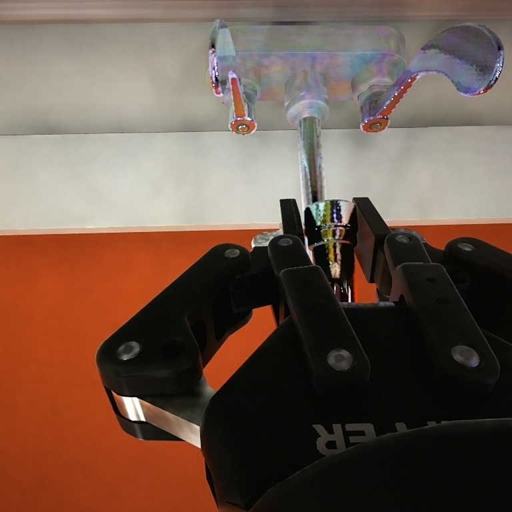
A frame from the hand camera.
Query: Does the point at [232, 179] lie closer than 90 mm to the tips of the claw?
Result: Nope
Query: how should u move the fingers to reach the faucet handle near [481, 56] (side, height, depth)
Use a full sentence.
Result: Using the gripper's own axes, the move from the fingertips to the faucet handle near [481, 56] is 79 mm to the right, 63 mm up and 48 mm forward.
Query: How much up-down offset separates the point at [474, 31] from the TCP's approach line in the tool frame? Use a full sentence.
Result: Relative to where the jaws point in the wrist view, the point at [474, 31] is 73 mm up.
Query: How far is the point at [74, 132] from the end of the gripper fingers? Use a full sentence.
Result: Distance from the claw tips to the point at [74, 132] is estimated at 312 mm.
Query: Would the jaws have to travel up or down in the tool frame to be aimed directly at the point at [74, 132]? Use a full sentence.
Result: In the gripper's frame, the vertical direction toward the point at [74, 132] is down.
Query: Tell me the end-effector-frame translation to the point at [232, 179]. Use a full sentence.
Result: The TCP reaches the point at [232, 179] after a tool-frame translation of 51 mm to the left, 50 mm down and 195 mm forward.
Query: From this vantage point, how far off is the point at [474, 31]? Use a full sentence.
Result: The distance from the camera to the point at [474, 31] comes out to 185 mm.
